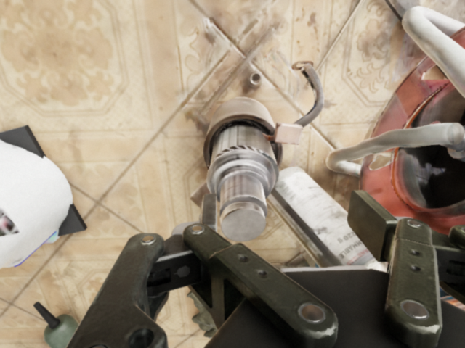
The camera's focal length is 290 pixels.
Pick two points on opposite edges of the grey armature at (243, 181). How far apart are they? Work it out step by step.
Real size: about 5.5 cm
Edges: (207, 174), (273, 187)
Size in the image = sqrt((273 - 207)^2 + (187 - 174)^2) = 67 px
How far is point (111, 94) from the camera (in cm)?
36.0
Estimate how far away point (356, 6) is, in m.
0.310
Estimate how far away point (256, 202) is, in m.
0.193
